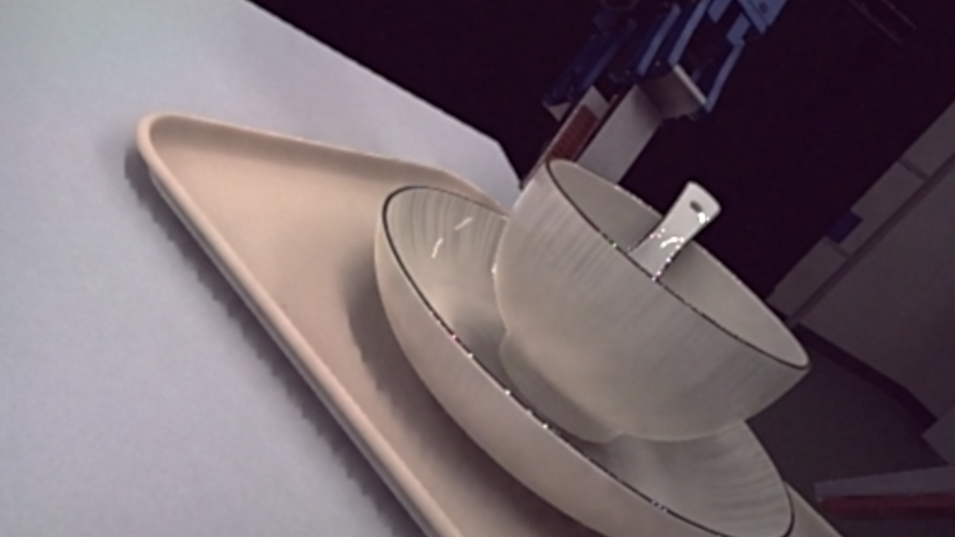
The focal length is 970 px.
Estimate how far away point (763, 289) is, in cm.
202.8
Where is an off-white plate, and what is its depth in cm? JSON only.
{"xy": [696, 517], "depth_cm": 34.6}
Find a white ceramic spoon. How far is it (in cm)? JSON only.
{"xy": [663, 239], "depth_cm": 39.0}
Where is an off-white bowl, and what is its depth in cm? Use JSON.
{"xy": [607, 310], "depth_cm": 30.4}
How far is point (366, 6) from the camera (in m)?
1.668
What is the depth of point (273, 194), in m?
0.386
